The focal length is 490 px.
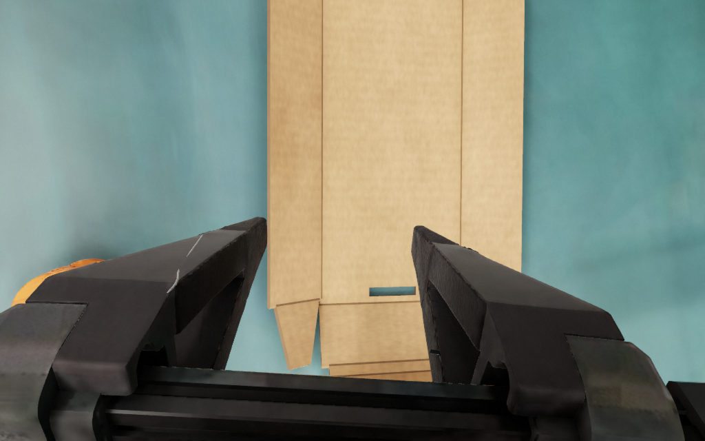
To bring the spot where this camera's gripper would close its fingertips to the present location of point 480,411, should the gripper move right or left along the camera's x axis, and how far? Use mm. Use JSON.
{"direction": "right", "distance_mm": 27}

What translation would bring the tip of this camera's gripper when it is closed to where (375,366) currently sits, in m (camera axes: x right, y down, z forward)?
(0.016, 0.066, 0.076)

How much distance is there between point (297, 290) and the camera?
9.38 inches

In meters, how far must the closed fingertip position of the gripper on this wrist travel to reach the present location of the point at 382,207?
0.09

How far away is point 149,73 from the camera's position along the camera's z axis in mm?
233

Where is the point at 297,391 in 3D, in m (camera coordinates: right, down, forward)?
(-0.010, 0.030, 0.087)

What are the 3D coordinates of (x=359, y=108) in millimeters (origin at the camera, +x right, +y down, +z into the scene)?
(4, -57, 250)

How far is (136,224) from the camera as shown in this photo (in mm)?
234

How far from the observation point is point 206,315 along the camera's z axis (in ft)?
0.45

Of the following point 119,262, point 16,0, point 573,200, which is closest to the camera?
point 119,262

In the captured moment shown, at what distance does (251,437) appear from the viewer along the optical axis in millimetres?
85

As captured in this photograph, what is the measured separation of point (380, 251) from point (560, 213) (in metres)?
0.11

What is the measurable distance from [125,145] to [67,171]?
1.10 inches

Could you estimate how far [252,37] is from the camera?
24.2cm

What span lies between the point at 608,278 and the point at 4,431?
0.29m

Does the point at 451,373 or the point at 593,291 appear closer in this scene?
the point at 451,373

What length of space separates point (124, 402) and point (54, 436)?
0.036 ft

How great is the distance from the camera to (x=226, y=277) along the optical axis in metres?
0.13

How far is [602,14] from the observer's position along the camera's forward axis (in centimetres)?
27.8

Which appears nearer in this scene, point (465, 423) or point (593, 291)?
point (465, 423)

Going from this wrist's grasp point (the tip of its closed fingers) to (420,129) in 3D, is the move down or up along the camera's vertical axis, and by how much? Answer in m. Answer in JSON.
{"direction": "up", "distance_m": 0.052}

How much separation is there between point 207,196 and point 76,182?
59 millimetres

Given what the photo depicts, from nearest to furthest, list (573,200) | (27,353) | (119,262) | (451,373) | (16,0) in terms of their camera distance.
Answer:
(27,353)
(119,262)
(451,373)
(16,0)
(573,200)

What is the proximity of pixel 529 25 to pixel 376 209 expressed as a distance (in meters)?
0.13

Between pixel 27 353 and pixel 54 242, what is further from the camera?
pixel 54 242

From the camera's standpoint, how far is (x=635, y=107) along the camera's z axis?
284mm

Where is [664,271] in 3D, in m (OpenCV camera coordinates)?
(0.183, 0.030, 0.290)
